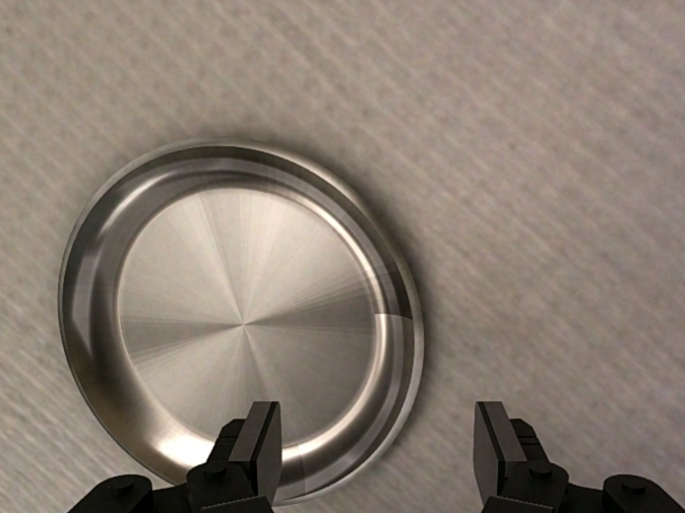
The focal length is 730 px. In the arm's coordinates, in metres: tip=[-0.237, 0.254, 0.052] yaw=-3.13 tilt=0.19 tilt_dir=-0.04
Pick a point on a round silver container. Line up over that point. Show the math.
Round silver container: at (182, 291)
Going straight down, the gripper lands at: (409, 365)
Gap right in the image ≈ -0.089 m
Gap up in the image ≈ 0.020 m
Image right, in the arm's axes = (cos(yaw), sin(yaw)) = (cos(-3.13), sin(-3.13)) = (-1.000, -0.012)
Image up, in the arm's axes = (-sin(yaw), cos(yaw)) = (0.012, -1.000)
Move = gap right × image right + gap up × image up = -0.089 × (-1.000, -0.012) + 0.020 × (0.012, -1.000) = (0.089, -0.019) m
Target = tip + move = (-0.237, 0.254) + (0.089, -0.019) = (-0.148, 0.235) m
Distance to move = √(0.089² + (-0.019)²) = 0.091 m
Lined up before the move (within 0.02 m)? 0.091 ≥ 0.02, so no
